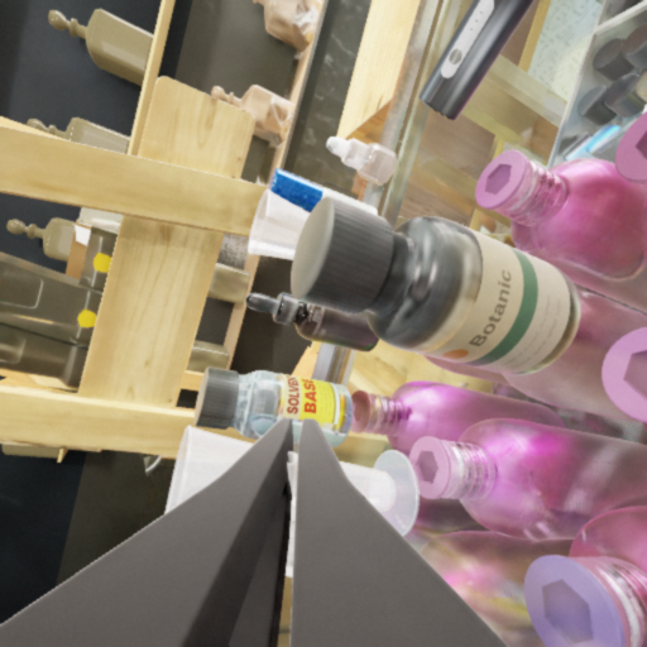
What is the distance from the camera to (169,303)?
15.83 inches

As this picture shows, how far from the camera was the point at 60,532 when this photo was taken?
1.162 meters

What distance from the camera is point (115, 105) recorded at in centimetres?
99.8

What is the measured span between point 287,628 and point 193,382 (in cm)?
127.9

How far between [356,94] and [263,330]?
0.812 meters

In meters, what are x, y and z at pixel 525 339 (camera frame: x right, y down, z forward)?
(0.073, 0.006, 0.130)

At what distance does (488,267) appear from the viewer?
119 mm

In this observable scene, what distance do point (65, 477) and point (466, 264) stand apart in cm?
143.1

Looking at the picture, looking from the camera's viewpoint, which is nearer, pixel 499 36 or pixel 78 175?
pixel 499 36

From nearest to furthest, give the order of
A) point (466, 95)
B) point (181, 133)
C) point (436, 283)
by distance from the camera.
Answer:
1. point (436, 283)
2. point (466, 95)
3. point (181, 133)

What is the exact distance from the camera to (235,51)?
3.514 ft

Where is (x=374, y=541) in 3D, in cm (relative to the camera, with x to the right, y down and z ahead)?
(0.5, 2.3, 3.7)

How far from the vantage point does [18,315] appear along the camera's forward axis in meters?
0.372

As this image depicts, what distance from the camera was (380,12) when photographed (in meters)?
0.610

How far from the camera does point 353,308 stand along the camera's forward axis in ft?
0.398

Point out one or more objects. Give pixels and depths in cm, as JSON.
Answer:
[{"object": "dark bottle", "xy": [439, 291], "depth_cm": 11.4}]

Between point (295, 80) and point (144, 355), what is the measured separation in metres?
1.085

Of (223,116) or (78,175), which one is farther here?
(223,116)
